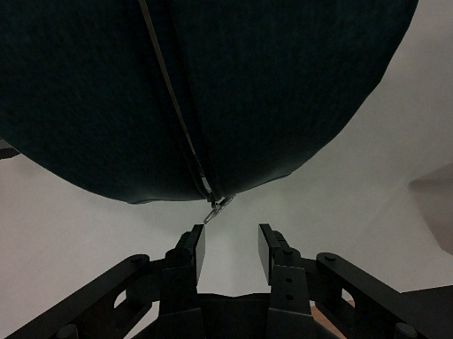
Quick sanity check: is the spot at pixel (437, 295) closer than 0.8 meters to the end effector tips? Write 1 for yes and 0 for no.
1
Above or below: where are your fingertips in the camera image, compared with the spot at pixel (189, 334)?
above
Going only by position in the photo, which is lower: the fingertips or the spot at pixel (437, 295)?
the spot at pixel (437, 295)
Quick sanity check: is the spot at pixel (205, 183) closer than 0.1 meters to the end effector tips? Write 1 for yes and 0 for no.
1
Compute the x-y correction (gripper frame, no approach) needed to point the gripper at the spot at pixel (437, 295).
0.343 meters to the right, 0.185 meters down
